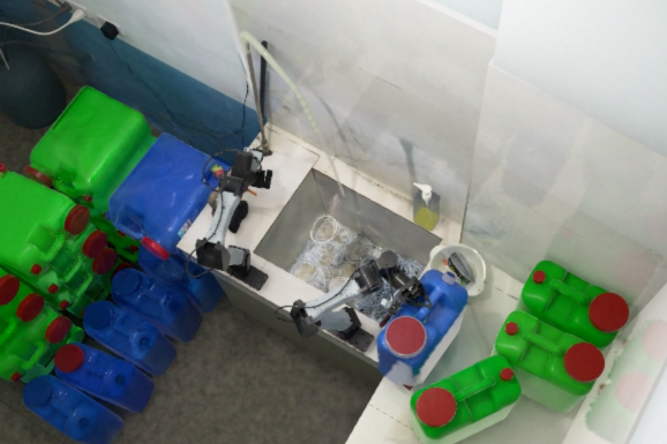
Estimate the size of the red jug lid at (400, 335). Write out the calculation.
Actual size ≈ 11.4 cm
Endpoints: (386, 335), (424, 335)
Apparent size = 424 - 386 = 38 px
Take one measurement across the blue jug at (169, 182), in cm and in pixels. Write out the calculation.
Actual size ≈ 42.1 cm
Endpoints: (135, 239), (191, 146)
Apparent size = √((191 - 135)² + (239 - 146)²) = 109 px
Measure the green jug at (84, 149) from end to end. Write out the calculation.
Actual size ≈ 42.0 cm
Endpoints: (56, 188), (119, 102)
Apparent size = √((119 - 56)² + (188 - 102)²) = 107 px
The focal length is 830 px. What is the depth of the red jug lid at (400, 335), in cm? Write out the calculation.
Distance from the camera = focal length · actual size / apparent size = 830 · 11.4 / 38 = 249.0 cm
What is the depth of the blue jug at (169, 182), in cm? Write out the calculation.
Distance from the camera = focal length · actual size / apparent size = 830 · 42.1 / 109 = 320.6 cm
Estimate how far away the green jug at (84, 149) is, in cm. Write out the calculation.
Distance from the camera = focal length · actual size / apparent size = 830 · 42.0 / 107 = 325.8 cm
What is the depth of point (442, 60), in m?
2.234
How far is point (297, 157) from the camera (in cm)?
326.8
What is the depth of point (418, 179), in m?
2.992
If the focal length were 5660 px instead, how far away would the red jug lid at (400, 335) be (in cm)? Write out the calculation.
Distance from the camera = focal length · actual size / apparent size = 5660 · 11.4 / 38 = 1698.0 cm
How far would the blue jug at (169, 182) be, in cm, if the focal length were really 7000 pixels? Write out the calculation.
Distance from the camera = focal length · actual size / apparent size = 7000 · 42.1 / 109 = 2703.7 cm
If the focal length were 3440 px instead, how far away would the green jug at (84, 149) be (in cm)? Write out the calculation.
Distance from the camera = focal length · actual size / apparent size = 3440 · 42.0 / 107 = 1350.3 cm
